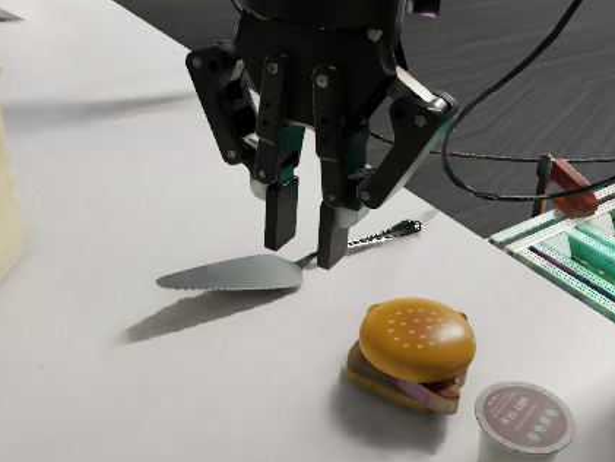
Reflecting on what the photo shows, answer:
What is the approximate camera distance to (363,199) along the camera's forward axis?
1.113 ft

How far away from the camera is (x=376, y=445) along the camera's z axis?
0.41 m

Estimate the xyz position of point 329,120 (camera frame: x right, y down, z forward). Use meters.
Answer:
(0.010, -0.049, 0.327)

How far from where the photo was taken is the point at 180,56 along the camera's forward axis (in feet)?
3.14

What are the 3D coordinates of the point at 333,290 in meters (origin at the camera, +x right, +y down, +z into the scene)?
(0.019, 0.043, 0.530)

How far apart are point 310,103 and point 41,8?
92.3cm

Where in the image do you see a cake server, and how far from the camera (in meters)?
(265,277), 0.527 meters

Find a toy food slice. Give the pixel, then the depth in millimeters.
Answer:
(370,379), 439 millimeters

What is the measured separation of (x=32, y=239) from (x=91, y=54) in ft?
1.45

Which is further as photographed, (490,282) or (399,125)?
(490,282)

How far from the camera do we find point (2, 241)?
530 millimetres

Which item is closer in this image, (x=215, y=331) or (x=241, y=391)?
(x=241, y=391)

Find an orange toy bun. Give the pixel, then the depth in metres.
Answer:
(430, 356), 0.417 metres

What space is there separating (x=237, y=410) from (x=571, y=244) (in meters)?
0.48

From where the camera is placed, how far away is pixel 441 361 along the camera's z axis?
1.364 ft

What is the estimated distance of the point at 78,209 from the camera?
0.62 metres

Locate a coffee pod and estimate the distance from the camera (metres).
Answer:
[539, 424], 0.360 metres

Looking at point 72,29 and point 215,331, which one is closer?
point 215,331

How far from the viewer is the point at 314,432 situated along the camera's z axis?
41.4cm

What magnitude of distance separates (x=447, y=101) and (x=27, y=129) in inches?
21.76

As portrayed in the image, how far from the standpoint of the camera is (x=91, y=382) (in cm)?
44.6
